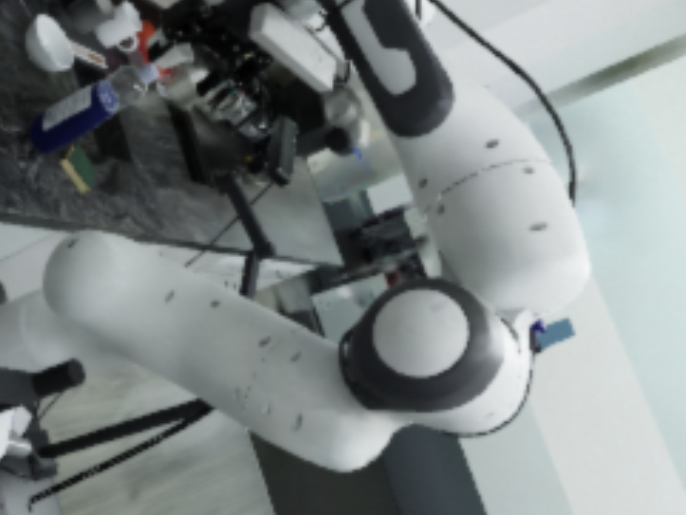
Q: How far into the scene is the point at (x=499, y=308), counting from the camera?
A: 71 cm
Q: Estimate depth: the blue dish soap bottle at (x=46, y=140).
A: 137 cm
Q: Can you estimate how far the blue dish soap bottle at (x=46, y=140) is from the point at (x=18, y=254)?
A: 29 cm
